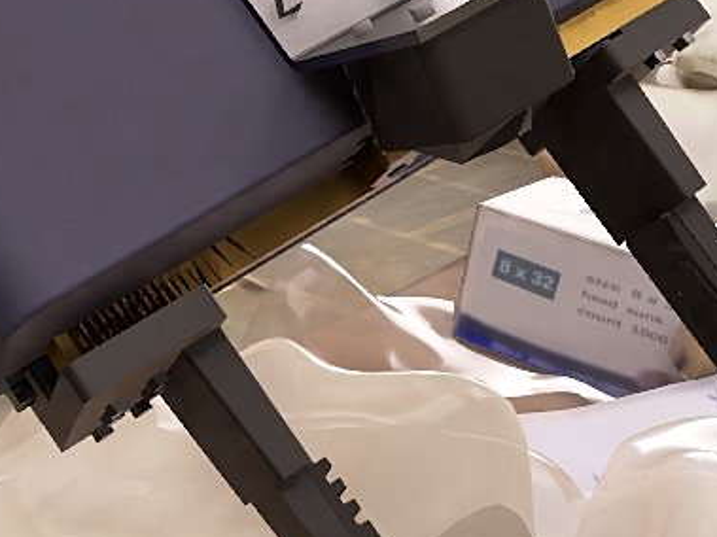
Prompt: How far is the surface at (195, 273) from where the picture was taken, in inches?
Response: 7.9

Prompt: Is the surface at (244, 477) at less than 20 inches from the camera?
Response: Yes.

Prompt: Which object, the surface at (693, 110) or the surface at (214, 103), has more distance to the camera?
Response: surface at (693, 110)

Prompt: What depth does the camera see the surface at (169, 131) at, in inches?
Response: 7.3

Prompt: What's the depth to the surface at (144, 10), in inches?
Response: 7.5

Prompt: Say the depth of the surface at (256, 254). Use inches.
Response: 8.0

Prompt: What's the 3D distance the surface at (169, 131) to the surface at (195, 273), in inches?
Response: 1.0

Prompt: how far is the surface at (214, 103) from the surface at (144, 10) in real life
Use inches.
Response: 0.7

